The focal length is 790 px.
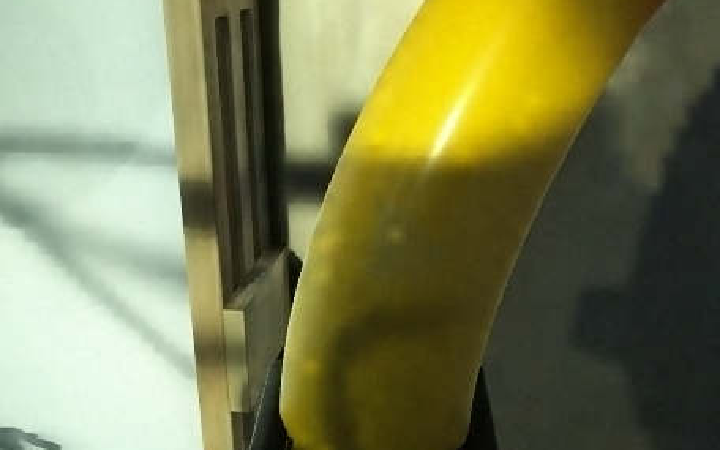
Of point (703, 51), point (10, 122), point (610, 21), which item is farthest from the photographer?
point (10, 122)

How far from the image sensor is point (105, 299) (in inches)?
10.49

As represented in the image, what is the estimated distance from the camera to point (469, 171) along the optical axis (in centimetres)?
11.8

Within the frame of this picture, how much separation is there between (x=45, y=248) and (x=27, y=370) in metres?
0.049

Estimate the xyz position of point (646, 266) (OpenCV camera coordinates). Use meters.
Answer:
(0.084, 0.012, 0.229)

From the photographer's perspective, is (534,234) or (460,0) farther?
(534,234)

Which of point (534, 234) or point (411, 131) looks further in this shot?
point (534, 234)

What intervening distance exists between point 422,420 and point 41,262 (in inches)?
6.97

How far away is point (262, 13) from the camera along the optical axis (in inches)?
8.69

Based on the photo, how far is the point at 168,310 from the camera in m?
0.264

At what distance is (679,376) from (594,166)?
7.3cm

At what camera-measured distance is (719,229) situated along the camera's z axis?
0.222 m

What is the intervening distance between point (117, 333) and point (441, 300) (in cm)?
17.6

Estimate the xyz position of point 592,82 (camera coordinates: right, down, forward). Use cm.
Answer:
(3.5, -2.2, 11.9)

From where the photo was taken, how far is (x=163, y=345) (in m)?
0.269

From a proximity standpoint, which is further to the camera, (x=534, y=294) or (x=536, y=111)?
(x=534, y=294)

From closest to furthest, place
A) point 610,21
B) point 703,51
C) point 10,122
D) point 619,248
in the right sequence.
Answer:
point 610,21 → point 703,51 → point 619,248 → point 10,122

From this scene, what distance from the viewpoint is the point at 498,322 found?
0.242 metres

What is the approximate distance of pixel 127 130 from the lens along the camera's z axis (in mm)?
245

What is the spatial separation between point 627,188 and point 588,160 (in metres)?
0.014

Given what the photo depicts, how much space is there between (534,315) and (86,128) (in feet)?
0.488

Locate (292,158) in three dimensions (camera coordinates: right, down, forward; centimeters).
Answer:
(-2.0, -1.9, 23.4)

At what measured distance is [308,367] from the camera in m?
0.135
